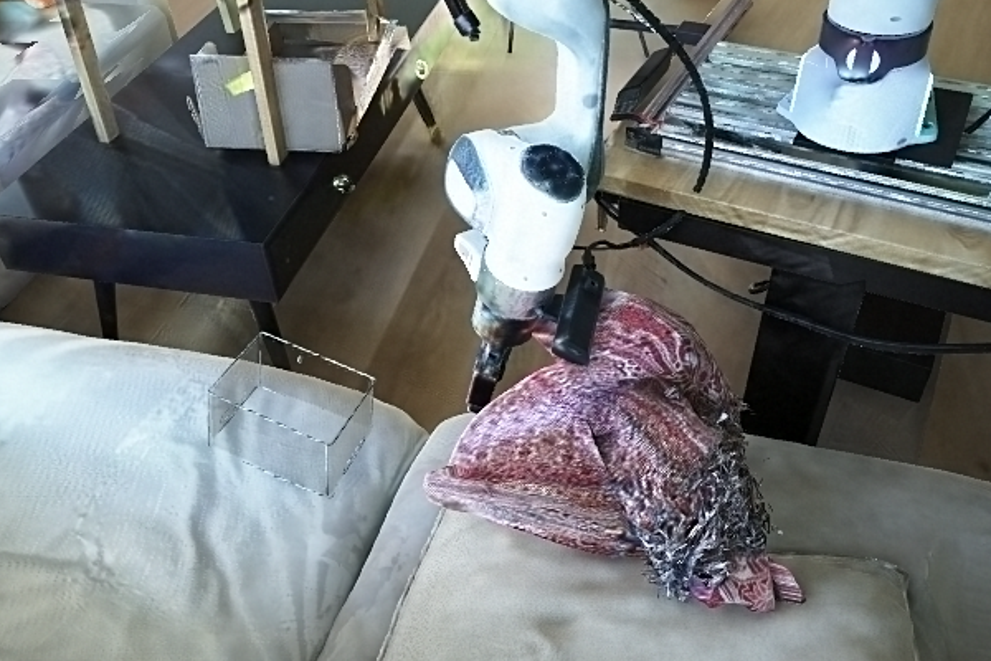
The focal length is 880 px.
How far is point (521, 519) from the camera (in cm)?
100.2
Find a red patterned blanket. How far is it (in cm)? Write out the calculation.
Pixel: (623, 460)
Opposite edges: (607, 556), (699, 335)
Size in the image = √((699 − 607)² + (556 − 335)²) = 239 px
Real size ≈ 27.4 cm
Depth = focal length × real size ÷ size in the image = 880 × 27.4 ÷ 239 = 100.9 cm
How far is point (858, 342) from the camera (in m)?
1.079
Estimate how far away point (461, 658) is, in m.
0.911
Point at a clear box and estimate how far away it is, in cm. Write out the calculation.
Pixel: (314, 430)
Opposite edges: (215, 381), (363, 443)
Size in the image = √((363 − 215)² + (443 − 381)²) = 160 px
Real size ≈ 22.7 cm
Depth = focal length × real size ÷ size in the image = 880 × 22.7 ÷ 160 = 124.8 cm
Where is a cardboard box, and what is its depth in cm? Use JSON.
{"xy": [321, 121], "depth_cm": 171.8}
